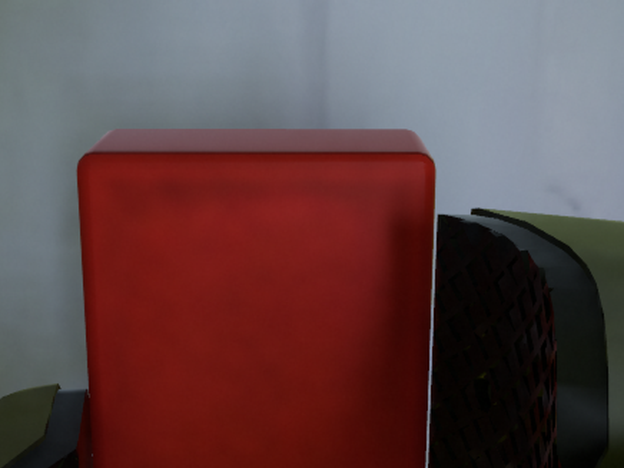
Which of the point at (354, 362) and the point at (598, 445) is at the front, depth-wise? Weighing the point at (354, 362) against the point at (598, 445) for camera distance, the nearer is the point at (598, 445).
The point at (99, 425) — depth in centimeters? Looking through the camera, the point at (99, 425) is about 8.9 cm away.
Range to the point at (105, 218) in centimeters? The point at (105, 218) sits 8.4 cm from the camera.
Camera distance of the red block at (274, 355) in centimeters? The camera is separated from the red block at (274, 355) by 8.7 cm.
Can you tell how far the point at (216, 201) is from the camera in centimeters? Relative to the camera, the point at (216, 201) sits at a depth of 8.4 cm.
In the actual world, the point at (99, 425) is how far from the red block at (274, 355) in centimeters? The 3D distance between the point at (99, 425) and the red block at (274, 355) comes to 1.7 cm.
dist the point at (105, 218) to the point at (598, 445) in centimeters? Measured point to point, the point at (105, 218) and the point at (598, 445) are 4.6 cm apart.
